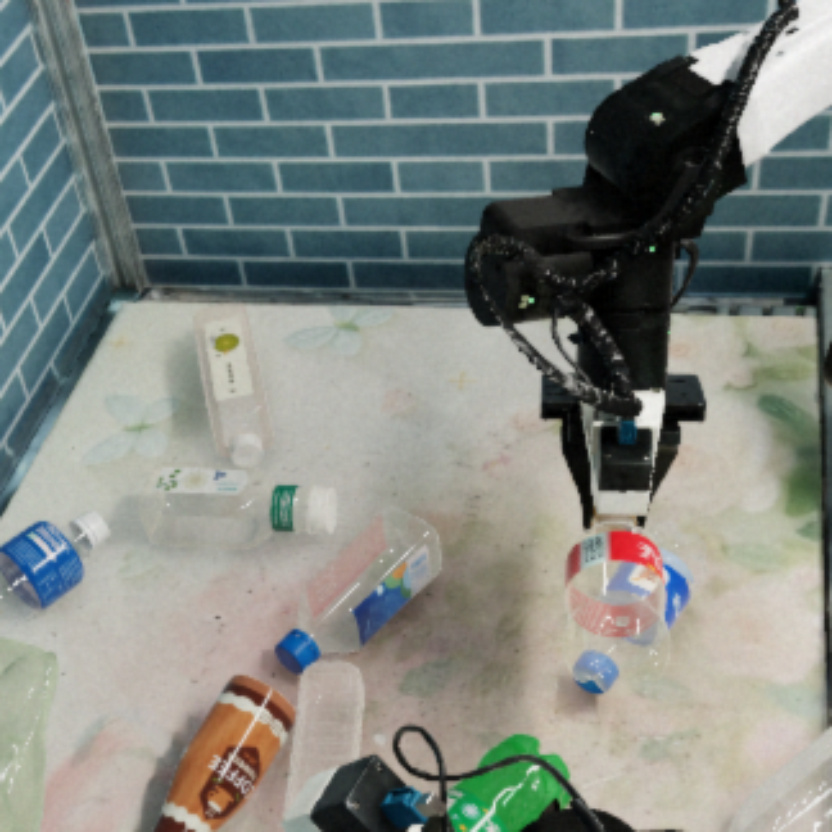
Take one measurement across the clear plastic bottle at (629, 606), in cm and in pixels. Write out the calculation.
True size: about 5.8 cm
Endpoints: (564, 606), (665, 606)
Size in the image = 665 - 564 = 101 px
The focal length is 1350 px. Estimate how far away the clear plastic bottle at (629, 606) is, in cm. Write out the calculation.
Distance from the camera = focal length * true size / size in the image = 1350 * 5.8 / 101 = 77.5 cm
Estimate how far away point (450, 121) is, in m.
1.294
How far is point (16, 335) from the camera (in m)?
1.318
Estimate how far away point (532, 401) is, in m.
1.235
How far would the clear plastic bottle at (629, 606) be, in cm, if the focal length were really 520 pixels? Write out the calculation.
Distance from the camera = focal length * true size / size in the image = 520 * 5.8 / 101 = 29.9 cm
